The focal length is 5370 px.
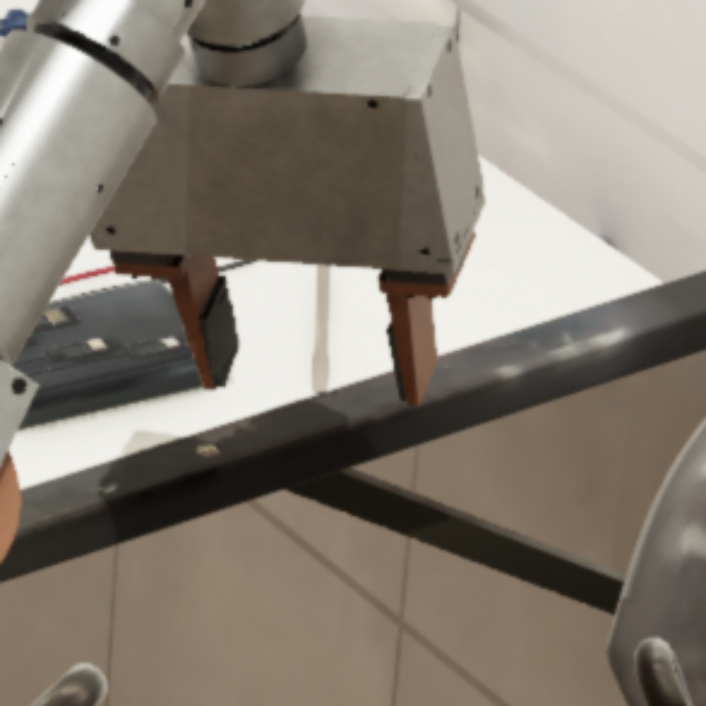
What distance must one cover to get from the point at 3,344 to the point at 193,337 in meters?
0.270

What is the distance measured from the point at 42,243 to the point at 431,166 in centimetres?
20.8

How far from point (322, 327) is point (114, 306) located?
3.56 inches

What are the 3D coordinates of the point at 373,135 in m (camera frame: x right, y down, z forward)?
(0.007, -0.078, 1.933)

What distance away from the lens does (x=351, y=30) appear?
76.86 inches

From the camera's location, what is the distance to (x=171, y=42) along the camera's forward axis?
1803 millimetres

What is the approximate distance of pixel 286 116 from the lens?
1939 millimetres

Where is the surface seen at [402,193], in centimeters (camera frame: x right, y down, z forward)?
(1.8, -5.8, 194.8)

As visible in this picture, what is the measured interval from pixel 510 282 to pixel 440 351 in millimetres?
70

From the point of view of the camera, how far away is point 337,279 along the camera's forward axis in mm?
2324

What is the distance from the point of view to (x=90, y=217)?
5.880 feet

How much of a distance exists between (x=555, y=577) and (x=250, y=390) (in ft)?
0.663

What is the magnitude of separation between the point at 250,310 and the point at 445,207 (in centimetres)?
35.6

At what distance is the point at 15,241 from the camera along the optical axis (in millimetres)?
1772

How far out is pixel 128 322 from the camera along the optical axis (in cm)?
224.3

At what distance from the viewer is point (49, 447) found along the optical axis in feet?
7.182

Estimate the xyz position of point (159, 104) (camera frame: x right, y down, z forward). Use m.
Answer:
(-0.070, -0.091, 1.954)

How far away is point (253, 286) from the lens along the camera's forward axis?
231.3 centimetres
